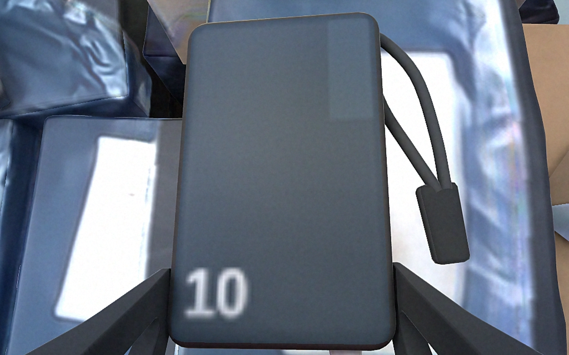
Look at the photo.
Looking at the spot at (270, 231) and the spot at (284, 7), the camera sits closer to the spot at (270, 231).
The camera depth at the power bank at (304, 180) is eleven centimetres.
For the spot at (479, 67) versus the spot at (196, 288), closer to the camera is the spot at (196, 288).
Looking at the spot at (14, 253) and the spot at (41, 353), the camera sits closer to the spot at (41, 353).
The estimated depth of the spot at (398, 19) from the camera is twenty-five centimetres.
